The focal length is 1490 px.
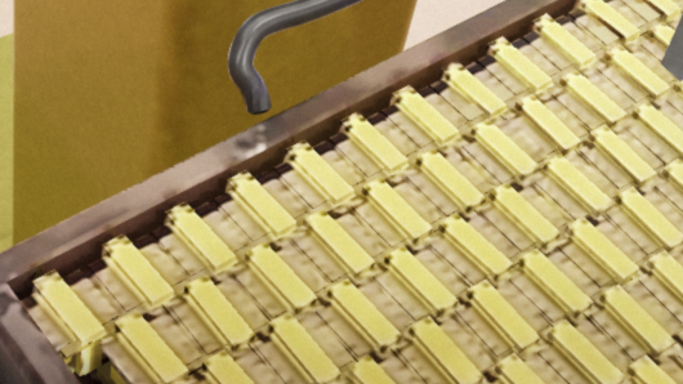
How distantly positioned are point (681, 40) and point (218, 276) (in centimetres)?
11.1

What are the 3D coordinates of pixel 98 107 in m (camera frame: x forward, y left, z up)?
(0.671, 0.110, 0.038)

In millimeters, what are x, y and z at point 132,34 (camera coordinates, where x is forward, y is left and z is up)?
(614, 87, 65)

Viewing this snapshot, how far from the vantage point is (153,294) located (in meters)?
0.30

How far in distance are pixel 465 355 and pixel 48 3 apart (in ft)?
1.36

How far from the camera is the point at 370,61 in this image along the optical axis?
26.95 inches

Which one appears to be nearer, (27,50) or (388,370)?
(388,370)

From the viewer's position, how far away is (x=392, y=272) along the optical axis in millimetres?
319

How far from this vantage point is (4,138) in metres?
0.95

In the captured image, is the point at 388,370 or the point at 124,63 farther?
the point at 124,63

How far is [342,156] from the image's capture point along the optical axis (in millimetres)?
338

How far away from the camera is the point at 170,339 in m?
0.30

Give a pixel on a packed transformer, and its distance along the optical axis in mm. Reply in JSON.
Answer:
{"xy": [615, 23], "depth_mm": 381}

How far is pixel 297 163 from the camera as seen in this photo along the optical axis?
33.3 centimetres

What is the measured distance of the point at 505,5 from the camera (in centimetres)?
37.8

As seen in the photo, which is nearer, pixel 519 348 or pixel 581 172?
pixel 519 348

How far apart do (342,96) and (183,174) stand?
0.151ft

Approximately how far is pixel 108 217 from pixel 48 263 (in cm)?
1.7
